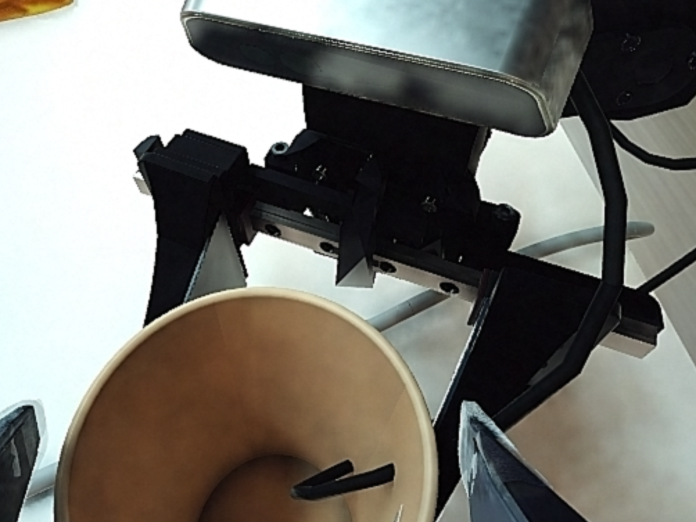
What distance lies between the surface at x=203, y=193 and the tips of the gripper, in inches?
Roughly 2.8 inches.
